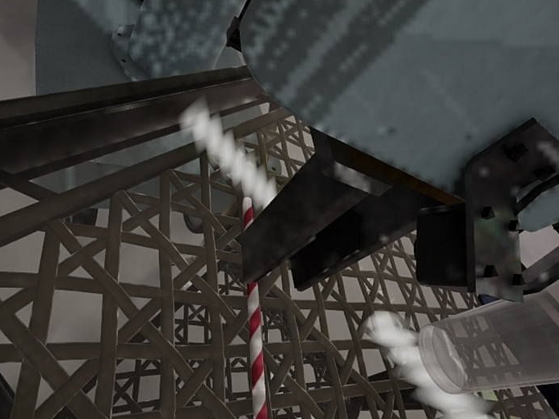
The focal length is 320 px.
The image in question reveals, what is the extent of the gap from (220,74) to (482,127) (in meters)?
0.26

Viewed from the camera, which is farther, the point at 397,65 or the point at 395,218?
the point at 395,218

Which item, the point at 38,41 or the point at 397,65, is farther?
the point at 38,41

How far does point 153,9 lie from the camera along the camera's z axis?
60.0 cm

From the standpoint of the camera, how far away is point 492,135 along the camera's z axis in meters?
0.09

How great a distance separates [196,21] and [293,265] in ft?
1.91

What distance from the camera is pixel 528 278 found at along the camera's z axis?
21.8cm

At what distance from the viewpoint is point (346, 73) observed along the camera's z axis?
0.218 feet

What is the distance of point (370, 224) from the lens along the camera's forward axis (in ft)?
0.50

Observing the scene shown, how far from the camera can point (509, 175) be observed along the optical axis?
9.6 cm

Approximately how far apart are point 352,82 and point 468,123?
35 mm

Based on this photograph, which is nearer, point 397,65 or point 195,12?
point 397,65

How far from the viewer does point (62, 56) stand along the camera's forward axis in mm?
584

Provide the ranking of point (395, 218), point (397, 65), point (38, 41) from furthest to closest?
point (38, 41) > point (395, 218) > point (397, 65)

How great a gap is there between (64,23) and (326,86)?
792 millimetres

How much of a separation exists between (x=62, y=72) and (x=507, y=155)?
0.69m

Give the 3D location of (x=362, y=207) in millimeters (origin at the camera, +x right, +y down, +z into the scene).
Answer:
(41, -1, 160)

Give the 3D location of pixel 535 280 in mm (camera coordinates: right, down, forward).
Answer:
(162, 45, 207)

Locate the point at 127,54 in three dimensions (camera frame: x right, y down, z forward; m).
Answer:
(-0.321, -0.329, 0.675)

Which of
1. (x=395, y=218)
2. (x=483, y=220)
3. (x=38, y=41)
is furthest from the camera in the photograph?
(x=38, y=41)

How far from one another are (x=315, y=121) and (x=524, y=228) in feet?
0.38

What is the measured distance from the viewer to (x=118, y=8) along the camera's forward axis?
0.76 m

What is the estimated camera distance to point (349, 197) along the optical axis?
0.12 meters
